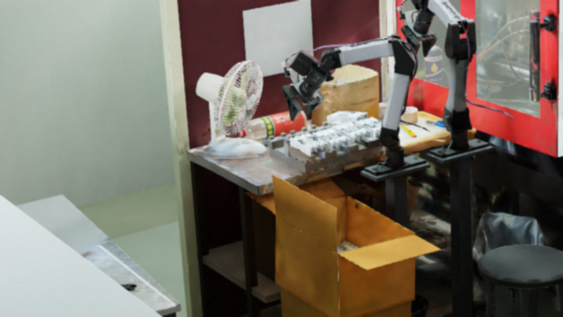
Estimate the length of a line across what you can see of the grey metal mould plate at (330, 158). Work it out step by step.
True size ~ 39.2 cm
Edge pixels: (269, 155), (378, 153)
Size in pixels = sqrt((378 - 269)**2 + (155 - 153)**2) = 109 px
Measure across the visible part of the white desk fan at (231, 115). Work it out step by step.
True size ~ 30.8 cm
Edge pixels: (228, 71), (234, 157)
Size in pixels = sqrt((234 - 228)**2 + (157 - 71)**2) = 86 px
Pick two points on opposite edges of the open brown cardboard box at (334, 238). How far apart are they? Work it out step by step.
True size ~ 40.6 cm
Edge pixels: (297, 297), (358, 201)
Size in pixels = sqrt((358 - 297)**2 + (297 - 201)**2) = 114 px
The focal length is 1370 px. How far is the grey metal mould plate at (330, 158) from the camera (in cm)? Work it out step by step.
Depth = focal length * true size / size in pixels = 1370 * 39.2 / 109 = 492.7 cm
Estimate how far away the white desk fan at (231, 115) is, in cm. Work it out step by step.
Depth = focal length * true size / size in pixels = 1370 * 30.8 / 86 = 490.7 cm
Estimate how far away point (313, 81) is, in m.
4.610
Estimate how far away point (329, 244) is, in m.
4.372
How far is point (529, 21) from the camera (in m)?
4.610
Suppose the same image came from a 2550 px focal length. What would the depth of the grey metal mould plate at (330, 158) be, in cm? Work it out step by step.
Depth = focal length * true size / size in pixels = 2550 * 39.2 / 109 = 917.1 cm
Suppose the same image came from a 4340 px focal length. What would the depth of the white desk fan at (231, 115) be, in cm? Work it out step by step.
Depth = focal length * true size / size in pixels = 4340 * 30.8 / 86 = 1554.3 cm
